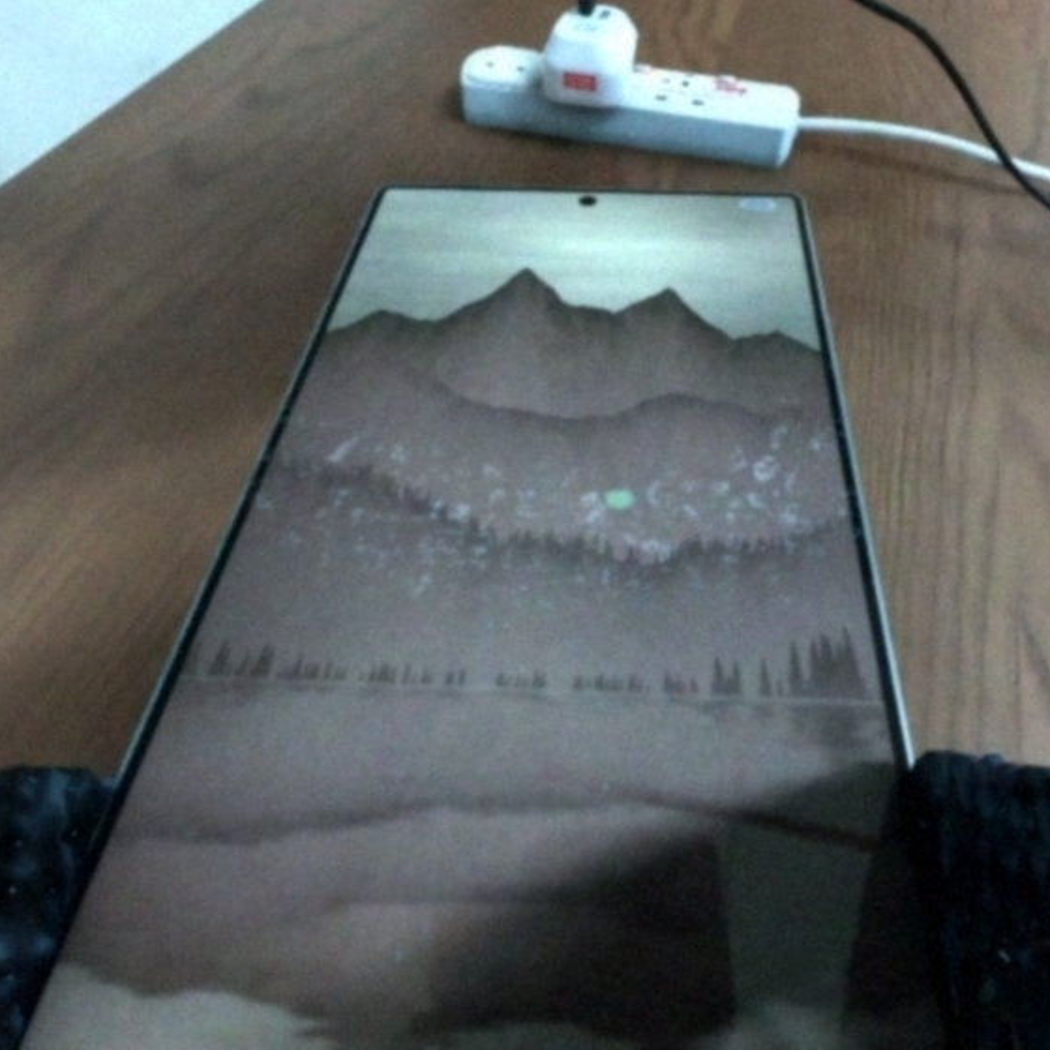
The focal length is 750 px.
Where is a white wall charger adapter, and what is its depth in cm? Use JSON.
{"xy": [597, 45], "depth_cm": 41.1}
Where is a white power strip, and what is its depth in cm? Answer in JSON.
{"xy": [683, 115], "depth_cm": 43.8}
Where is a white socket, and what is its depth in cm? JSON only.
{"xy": [516, 68], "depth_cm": 45.2}
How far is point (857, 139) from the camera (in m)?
0.476
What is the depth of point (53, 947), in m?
0.064
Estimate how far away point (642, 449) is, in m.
0.099
